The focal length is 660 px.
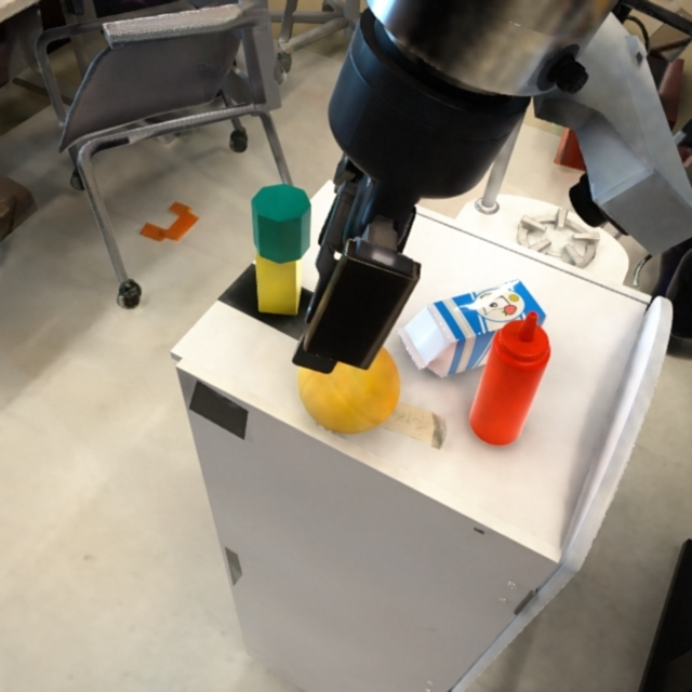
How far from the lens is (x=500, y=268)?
1.817 feet

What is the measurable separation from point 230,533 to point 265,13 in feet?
3.13

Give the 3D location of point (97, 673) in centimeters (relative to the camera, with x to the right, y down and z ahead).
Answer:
(-41.0, 54.1, 108.8)

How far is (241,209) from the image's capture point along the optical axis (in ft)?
5.97

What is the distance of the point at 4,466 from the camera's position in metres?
1.31

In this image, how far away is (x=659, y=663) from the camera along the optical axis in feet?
3.61

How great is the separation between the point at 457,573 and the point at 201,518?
34.59 inches

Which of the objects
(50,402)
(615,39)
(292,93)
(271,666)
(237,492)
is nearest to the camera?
(615,39)

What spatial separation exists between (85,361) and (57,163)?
0.74m

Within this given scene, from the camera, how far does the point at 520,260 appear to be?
56.2 cm

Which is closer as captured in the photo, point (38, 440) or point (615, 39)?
point (615, 39)

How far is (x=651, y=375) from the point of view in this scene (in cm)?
42.4

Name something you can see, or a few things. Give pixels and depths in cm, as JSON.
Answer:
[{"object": "green block", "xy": [283, 231], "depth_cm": 43.5}, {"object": "red squeeze bottle", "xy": [509, 395], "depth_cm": 40.4}, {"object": "yellow block", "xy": [284, 282], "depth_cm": 48.0}]

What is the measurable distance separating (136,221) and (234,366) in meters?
1.42

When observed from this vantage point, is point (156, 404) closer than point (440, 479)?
No

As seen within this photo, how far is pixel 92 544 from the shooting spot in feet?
4.00

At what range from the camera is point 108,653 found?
110.8cm

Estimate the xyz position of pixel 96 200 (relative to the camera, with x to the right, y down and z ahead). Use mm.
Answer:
(-511, -298, 1349)
